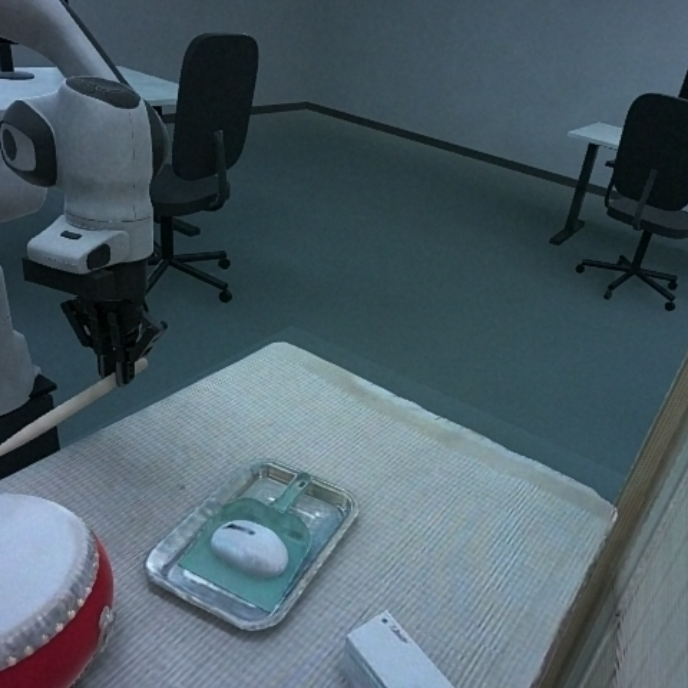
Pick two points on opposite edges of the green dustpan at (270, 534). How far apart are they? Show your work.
True span ≈ 13.2 cm
Edges: (222, 506), (305, 556)
Span in pixels = √((305 - 222)² + (556 - 506)²) = 97 px
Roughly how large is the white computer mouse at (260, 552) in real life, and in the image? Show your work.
True span ≈ 10.4 cm
Edges: (213, 533), (287, 563)
Span in pixels = √((287 - 213)² + (563 - 533)²) = 80 px
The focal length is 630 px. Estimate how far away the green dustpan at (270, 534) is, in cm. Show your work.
Distance from the camera = focal length · true span / span in pixels = 630 · 13.2 / 97 = 85.7 cm
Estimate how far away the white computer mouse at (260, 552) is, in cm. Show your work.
Distance from the camera = focal length · true span / span in pixels = 630 · 10.4 / 80 = 81.9 cm
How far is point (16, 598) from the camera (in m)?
0.576
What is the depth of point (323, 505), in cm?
91.5
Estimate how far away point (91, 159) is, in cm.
63.4
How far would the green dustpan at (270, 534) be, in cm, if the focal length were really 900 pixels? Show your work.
Distance from the camera = focal length · true span / span in pixels = 900 · 13.2 / 97 = 122.5 cm
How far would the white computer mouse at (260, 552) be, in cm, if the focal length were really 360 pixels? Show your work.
Distance from the camera = focal length · true span / span in pixels = 360 · 10.4 / 80 = 46.8 cm
